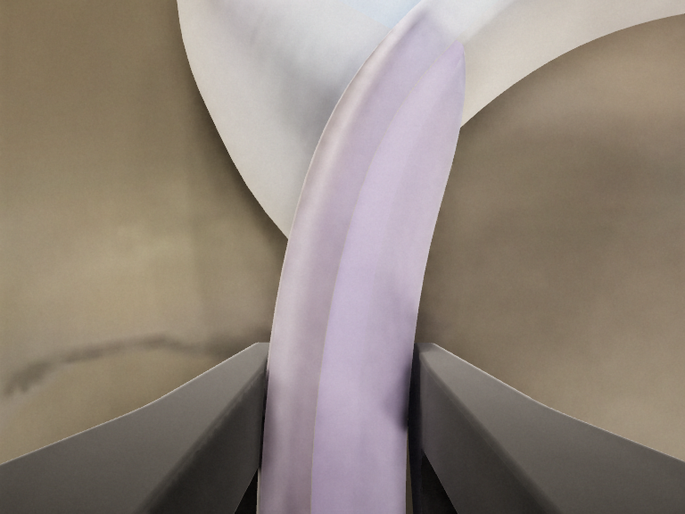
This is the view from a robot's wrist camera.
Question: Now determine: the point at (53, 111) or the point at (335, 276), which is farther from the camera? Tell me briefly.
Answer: I'd go with the point at (53, 111).

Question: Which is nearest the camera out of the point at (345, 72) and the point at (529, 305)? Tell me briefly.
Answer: The point at (345, 72) is closer.

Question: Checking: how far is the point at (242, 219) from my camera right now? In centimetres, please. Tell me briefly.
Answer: 11.6 cm or so.

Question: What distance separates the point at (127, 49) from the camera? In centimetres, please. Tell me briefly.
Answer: The point at (127, 49) sits about 12.2 cm away.

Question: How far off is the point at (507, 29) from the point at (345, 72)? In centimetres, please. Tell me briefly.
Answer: I get 2.3 cm.

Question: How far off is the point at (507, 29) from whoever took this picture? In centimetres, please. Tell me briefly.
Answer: The depth is 9.5 cm.

